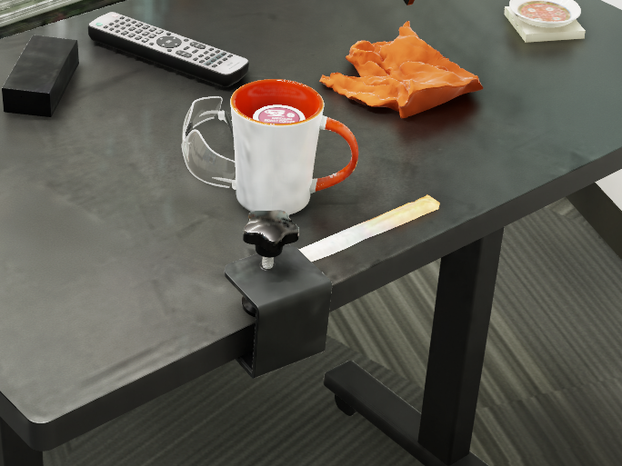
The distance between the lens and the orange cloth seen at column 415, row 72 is 1.6 m.
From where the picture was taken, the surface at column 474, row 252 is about 2.0 m away.
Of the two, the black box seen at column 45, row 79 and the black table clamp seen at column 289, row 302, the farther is the black box.
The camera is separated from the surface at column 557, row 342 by 2.6 m.
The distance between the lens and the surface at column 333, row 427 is 2.4 m.
